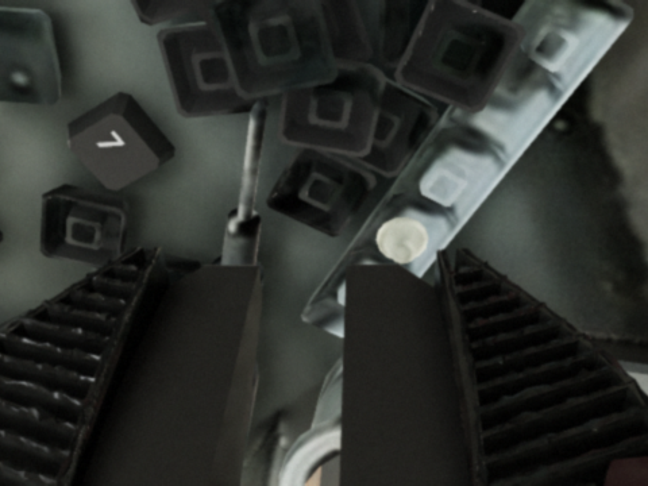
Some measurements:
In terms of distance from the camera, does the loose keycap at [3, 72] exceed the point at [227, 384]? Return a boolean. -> true
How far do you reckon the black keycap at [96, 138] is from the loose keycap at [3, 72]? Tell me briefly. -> Straight line: 0.020 m.
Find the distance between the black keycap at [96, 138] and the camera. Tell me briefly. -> Around 0.145 m.
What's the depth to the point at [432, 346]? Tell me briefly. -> The point at [432, 346] sits about 0.101 m away.
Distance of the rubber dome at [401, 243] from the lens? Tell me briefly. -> I'd estimate 0.149 m.
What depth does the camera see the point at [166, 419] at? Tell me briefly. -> Its depth is about 0.091 m.
